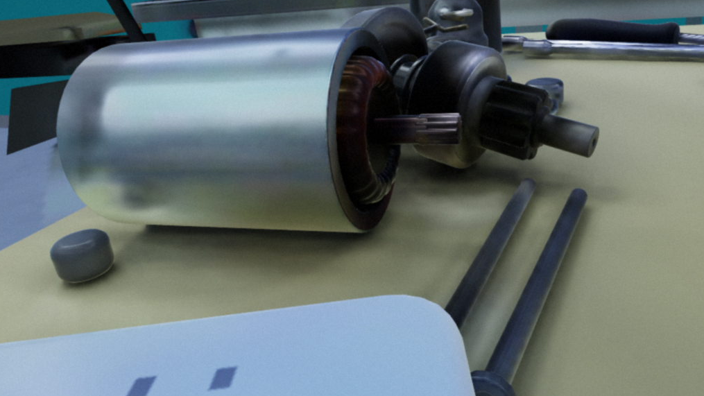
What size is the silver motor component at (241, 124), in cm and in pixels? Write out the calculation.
True size: about 12.2 cm
Endpoints: (57, 118), (461, 133)
Size in the image = sqrt((461 - 57)^2 + (133 - 118)^2) = 404 px
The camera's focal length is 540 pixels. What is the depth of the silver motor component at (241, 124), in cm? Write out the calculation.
Distance = focal length * true size / size in the image = 540 * 12.2 / 404 = 16.3 cm
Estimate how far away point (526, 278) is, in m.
0.144
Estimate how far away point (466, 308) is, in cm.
12.4
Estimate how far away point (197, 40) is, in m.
0.173
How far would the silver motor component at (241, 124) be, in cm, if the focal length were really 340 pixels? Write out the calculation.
Distance = focal length * true size / size in the image = 340 * 12.2 / 404 = 10.3 cm
